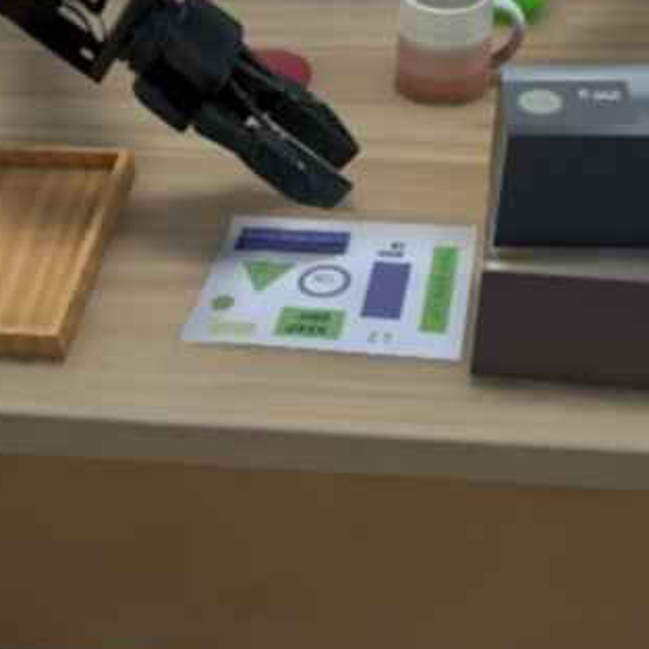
distance from the surface at (525, 324) to the white sticker sheet at (254, 305) is roughly 20.0 cm
Measured in 3D, the distance from the surface at (164, 98) to the surface at (604, 177) is 29.7 cm.
Along the camera's viewing axis, the white sticker sheet at (254, 305) is 71.4 cm out.
A straight line from the surface at (594, 220) to the surface at (591, 123) would be 6.0 cm long.
